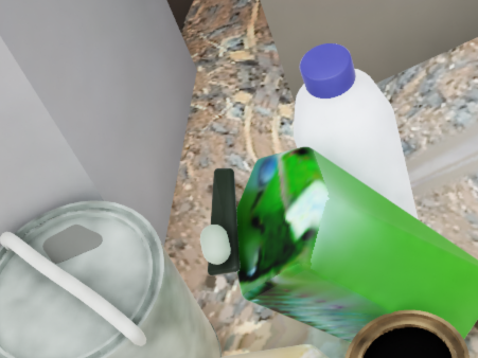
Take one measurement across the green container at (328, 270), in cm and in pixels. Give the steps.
True size: about 12.5 cm
Edges: (295, 320), (380, 194)
Size in the image = sqrt((380 - 295)^2 + (320 - 194)^2) = 152 px
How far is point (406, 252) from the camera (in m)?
0.76
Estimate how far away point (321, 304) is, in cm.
74.2
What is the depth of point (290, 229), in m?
0.70
